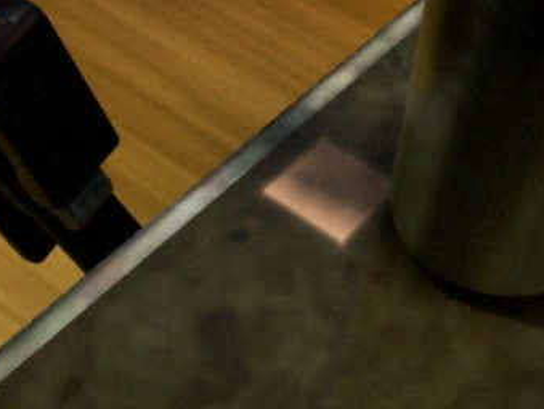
Q: distance from camera to pixel x=225, y=93?
A) 265 cm B) 171 cm C) 410 cm
A: B
Q: How far does pixel x=225, y=93 sit from pixel x=150, y=182?
A) 34 cm B) 24 cm C) 17 cm D) 12 cm
A: C
Q: What's the range from the camera to pixel x=150, y=182?
A) 728 cm B) 341 cm C) 160 cm
A: C
